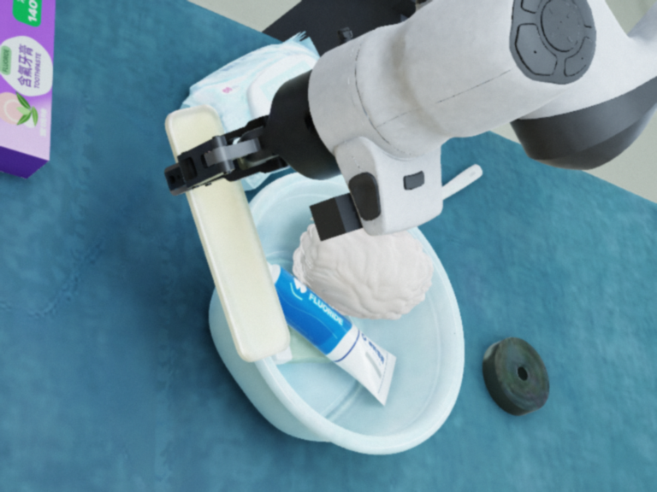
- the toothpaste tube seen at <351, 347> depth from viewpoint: 1.23 metres
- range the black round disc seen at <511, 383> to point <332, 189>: 0.31 metres
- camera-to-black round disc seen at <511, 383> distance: 1.41 metres
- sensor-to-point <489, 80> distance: 0.82 metres
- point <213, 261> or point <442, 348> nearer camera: Point <213, 261>
